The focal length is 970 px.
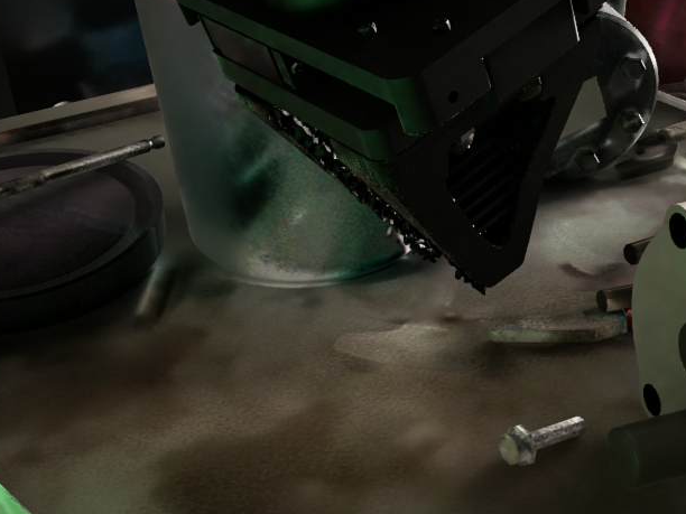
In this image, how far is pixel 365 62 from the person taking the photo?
0.609 feet

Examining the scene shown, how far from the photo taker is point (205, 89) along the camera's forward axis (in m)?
0.353

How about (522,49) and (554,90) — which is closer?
(522,49)

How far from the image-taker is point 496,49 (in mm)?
188

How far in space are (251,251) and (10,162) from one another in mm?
159

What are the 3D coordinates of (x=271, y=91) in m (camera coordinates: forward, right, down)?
(0.230, -0.017, -0.039)

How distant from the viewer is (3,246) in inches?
16.18

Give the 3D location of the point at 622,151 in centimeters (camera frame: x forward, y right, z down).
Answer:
(45.4, 13.0, -4.9)

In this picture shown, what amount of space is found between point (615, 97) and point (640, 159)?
1.36 inches

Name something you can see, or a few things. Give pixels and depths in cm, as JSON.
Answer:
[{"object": "red handled pliers", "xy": [561, 332], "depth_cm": 34.8}, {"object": "short screw", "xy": [524, 447], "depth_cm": 29.4}, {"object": "combination spanner", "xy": [650, 146], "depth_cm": 46.4}, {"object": "metal rod", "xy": [94, 161], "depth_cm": 45.0}, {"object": "long straight bar", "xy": [133, 111], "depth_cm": 55.0}]

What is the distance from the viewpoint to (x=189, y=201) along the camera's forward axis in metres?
0.400

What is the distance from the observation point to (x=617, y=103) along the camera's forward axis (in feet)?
1.446

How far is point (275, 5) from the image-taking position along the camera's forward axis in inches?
8.26

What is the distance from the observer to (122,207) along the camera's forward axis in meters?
0.433

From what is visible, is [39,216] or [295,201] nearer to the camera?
[295,201]

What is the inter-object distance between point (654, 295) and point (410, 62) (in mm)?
146

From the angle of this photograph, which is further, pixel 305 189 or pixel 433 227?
pixel 305 189

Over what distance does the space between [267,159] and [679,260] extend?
155 mm
